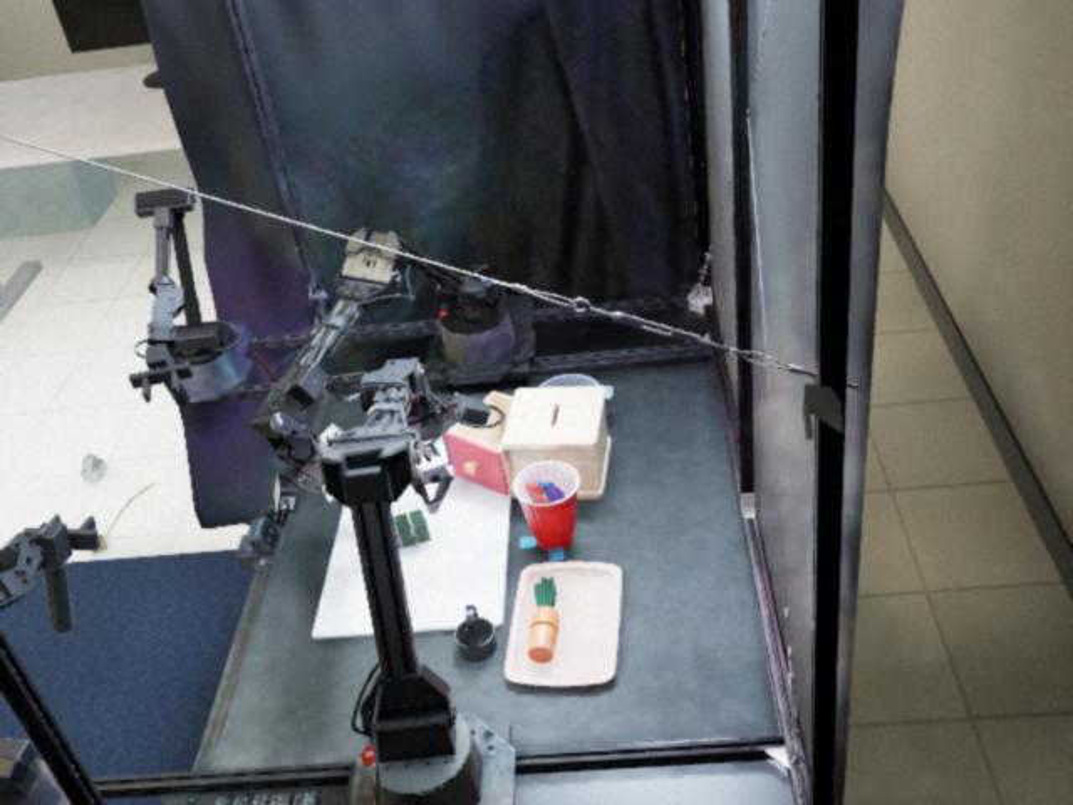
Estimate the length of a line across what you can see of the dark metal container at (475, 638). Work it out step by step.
True size ≈ 7.6 cm
Endpoints: (475, 605), (475, 662)
Size in the image = 662 − 605 = 57 px
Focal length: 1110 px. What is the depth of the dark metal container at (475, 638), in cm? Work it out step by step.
Depth = focal length × true size ÷ size in the image = 1110 × 7.6 ÷ 57 = 148.0 cm
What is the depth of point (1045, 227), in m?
2.414
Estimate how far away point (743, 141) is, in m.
1.316
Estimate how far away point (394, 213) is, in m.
2.082
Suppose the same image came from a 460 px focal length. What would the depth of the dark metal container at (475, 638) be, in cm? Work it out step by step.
Depth = focal length × true size ÷ size in the image = 460 × 7.6 ÷ 57 = 61.3 cm
